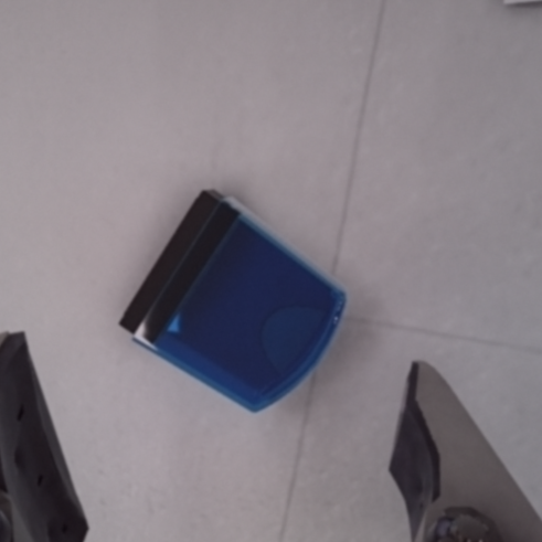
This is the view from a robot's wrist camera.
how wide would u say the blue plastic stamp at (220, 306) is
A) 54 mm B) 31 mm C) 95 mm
A
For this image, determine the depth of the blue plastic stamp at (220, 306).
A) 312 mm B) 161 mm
B
